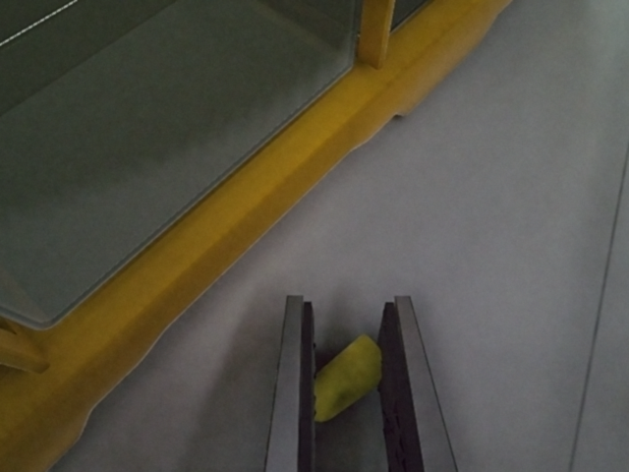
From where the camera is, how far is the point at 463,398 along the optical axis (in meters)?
0.118

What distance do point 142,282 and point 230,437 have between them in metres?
0.046

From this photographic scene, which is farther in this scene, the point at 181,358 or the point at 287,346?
the point at 181,358

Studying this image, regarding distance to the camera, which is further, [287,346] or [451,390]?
[451,390]

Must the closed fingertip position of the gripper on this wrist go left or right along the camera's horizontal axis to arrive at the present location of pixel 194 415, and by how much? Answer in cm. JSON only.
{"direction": "left", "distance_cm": 4.0}

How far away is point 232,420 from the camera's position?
11.6 cm

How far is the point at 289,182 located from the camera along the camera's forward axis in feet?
0.397

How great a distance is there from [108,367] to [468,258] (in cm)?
10.4

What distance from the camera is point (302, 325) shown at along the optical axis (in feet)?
0.325

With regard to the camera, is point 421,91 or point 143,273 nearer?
point 143,273

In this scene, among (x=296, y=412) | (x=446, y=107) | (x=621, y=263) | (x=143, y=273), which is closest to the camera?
(x=296, y=412)

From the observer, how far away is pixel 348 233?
0.140 metres

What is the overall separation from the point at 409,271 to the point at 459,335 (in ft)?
0.076

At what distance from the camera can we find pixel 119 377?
0.108 metres

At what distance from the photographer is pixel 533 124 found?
15.9cm

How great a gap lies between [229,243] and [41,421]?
0.057 m

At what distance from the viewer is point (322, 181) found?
5.83 inches

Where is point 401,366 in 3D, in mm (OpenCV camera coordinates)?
(18, 27, 92)

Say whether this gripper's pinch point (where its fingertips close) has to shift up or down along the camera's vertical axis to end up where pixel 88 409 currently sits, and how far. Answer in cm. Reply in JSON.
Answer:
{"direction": "down", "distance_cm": 1.8}

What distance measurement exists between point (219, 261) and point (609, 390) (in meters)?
0.110

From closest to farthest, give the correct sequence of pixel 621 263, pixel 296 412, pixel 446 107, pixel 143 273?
pixel 296 412 < pixel 143 273 < pixel 621 263 < pixel 446 107

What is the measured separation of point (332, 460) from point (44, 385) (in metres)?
0.069

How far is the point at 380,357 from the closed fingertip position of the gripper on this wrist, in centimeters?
1.1

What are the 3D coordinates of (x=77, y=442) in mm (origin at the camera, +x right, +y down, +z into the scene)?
(-61, 53, 114)

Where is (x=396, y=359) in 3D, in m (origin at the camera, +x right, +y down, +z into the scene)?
(0.017, 0.026, 0.094)

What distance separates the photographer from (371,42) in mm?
129

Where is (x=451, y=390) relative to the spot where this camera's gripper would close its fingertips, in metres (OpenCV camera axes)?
(0.029, 0.018, 0.006)
